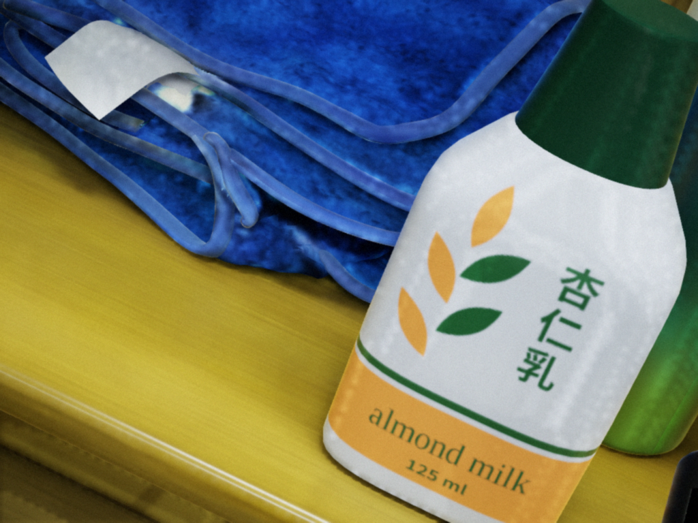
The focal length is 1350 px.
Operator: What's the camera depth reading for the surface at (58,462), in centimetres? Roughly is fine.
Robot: 54 cm.
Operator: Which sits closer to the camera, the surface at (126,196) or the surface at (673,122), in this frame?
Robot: The surface at (673,122).
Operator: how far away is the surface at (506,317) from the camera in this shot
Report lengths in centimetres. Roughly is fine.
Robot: 35 cm.
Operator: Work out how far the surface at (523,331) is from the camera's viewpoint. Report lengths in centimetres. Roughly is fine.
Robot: 35 cm.
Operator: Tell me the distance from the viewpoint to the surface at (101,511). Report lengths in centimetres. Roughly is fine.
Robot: 54 cm.
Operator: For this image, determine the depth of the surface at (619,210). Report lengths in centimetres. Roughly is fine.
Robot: 33 cm.
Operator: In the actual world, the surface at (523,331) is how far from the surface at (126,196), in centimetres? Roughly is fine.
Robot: 18 cm.
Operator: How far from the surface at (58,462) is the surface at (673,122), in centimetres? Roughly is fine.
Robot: 31 cm.
